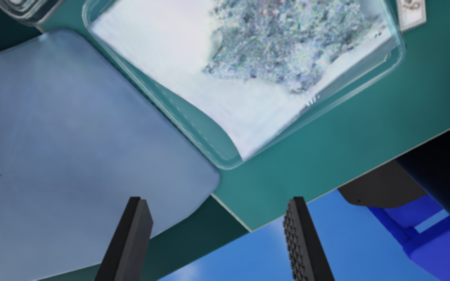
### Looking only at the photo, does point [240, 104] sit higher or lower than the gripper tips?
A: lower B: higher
B

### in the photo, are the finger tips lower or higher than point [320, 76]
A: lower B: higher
A

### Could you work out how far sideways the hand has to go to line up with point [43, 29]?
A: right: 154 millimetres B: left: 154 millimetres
B

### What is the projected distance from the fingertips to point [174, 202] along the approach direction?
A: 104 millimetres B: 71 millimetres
A

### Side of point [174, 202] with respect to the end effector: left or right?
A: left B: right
A

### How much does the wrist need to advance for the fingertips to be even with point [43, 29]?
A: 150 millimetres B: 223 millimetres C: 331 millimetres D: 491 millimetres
A

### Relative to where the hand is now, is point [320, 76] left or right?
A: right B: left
A

